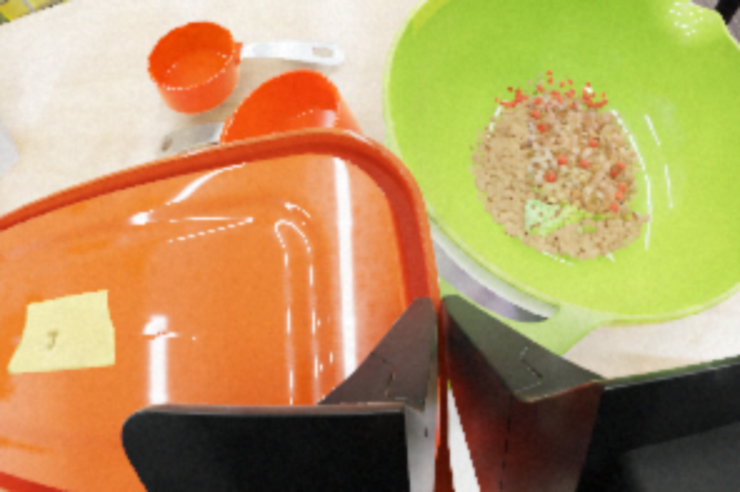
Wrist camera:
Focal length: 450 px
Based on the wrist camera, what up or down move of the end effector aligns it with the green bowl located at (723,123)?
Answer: The green bowl located at (723,123) is 4.9cm up.
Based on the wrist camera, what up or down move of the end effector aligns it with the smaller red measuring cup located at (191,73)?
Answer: The smaller red measuring cup located at (191,73) is 7.3cm up.
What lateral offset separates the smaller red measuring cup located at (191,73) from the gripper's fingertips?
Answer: Maybe 15.2cm left.
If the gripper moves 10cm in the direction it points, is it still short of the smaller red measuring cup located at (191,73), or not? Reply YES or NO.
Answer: YES.
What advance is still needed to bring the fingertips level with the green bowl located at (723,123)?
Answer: 10.3cm or so.
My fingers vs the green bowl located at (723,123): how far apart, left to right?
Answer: That's 16.7cm right.
